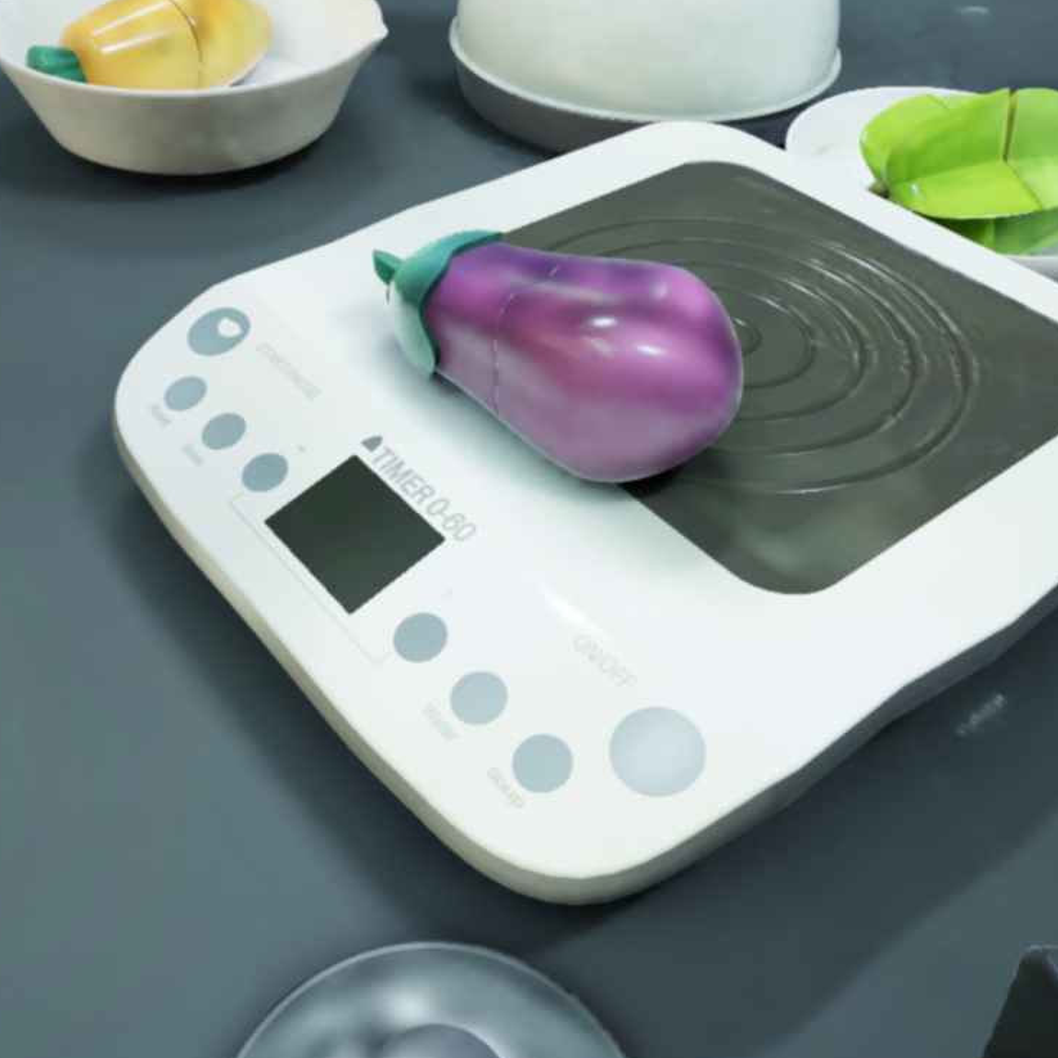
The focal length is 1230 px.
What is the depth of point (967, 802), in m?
0.203
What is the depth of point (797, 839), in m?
0.198
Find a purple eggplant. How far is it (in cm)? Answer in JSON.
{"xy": [614, 351], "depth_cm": 19.4}
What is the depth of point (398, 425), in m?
0.226
